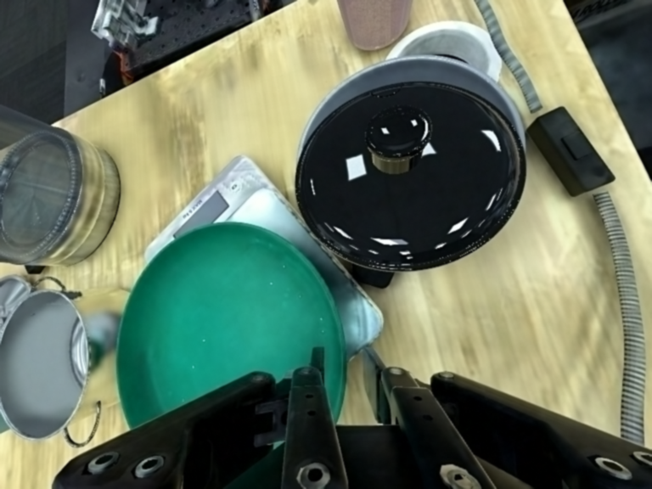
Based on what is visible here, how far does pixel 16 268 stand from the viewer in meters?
0.309

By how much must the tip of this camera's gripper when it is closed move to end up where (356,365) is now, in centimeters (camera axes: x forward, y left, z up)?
(4.3, -1.3, -2.3)

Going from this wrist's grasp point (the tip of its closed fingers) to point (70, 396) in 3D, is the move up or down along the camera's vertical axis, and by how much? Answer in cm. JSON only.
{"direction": "down", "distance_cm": 7.9}

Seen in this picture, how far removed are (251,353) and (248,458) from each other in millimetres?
102

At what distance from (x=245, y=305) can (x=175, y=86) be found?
10.96 inches

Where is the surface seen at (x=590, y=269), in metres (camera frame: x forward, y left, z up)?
(0.153, -0.174, -0.016)

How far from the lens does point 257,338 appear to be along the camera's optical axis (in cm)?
17.8

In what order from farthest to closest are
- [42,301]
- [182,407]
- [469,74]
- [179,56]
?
[179,56] > [42,301] > [469,74] > [182,407]

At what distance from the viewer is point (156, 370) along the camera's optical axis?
195 mm

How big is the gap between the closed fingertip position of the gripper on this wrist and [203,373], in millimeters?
122

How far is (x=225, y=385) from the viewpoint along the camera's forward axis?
0.275 feet

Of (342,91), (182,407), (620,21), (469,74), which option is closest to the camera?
(182,407)

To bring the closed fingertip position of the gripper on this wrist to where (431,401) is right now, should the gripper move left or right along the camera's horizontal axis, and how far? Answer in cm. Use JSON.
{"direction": "right", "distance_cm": 1.9}

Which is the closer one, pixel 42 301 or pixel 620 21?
pixel 42 301

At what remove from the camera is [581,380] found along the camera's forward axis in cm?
14.7

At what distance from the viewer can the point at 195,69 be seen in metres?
0.271

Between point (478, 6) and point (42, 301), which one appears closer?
point (478, 6)

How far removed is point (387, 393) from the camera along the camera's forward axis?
0.274 feet

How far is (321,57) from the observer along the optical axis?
0.229m

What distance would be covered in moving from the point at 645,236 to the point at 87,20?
88.6 centimetres

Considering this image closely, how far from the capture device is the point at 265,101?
0.239m

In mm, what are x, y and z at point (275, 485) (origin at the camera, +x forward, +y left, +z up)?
(47, 10, -48)

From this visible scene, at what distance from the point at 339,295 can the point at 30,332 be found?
30.5 centimetres

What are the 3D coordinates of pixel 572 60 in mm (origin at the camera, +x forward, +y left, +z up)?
(171, -182, 135)

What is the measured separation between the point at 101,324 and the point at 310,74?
29.4cm

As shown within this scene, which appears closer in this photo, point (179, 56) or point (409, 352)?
point (409, 352)

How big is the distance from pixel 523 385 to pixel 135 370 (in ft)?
0.944
